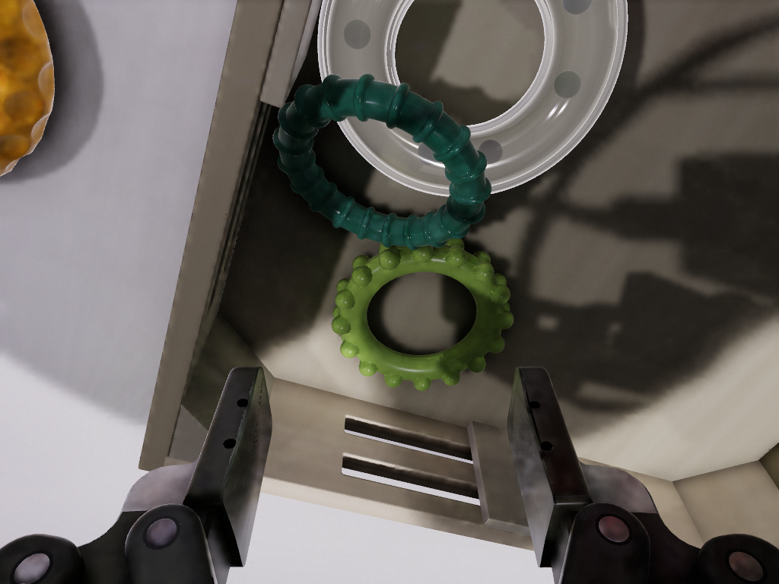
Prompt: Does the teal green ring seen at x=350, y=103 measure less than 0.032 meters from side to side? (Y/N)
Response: N

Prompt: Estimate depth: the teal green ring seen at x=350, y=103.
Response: 0.142 meters

